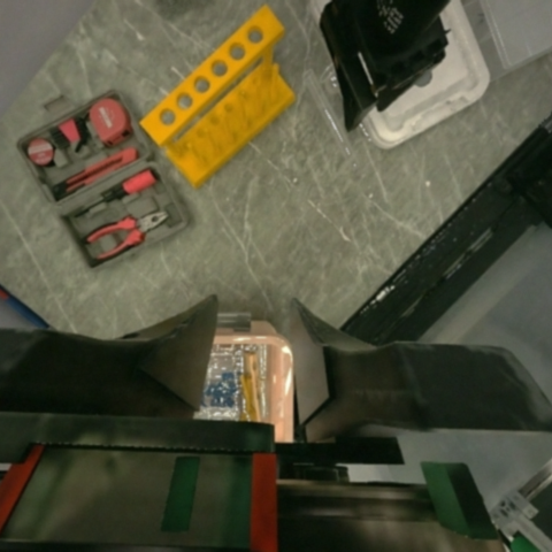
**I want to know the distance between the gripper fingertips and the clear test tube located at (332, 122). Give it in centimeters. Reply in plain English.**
Distance from the fingertips to the clear test tube located at (332, 122): 37.3 centimeters.

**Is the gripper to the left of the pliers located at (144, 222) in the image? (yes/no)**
no

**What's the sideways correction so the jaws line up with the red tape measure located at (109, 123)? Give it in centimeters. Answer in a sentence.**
The arm's lateral step to align the jaws with the red tape measure located at (109, 123) is 25.5 centimeters to the left.

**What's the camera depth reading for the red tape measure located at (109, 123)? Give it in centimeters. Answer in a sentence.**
Seen from the camera, the red tape measure located at (109, 123) lies at a depth of 35.1 centimeters.

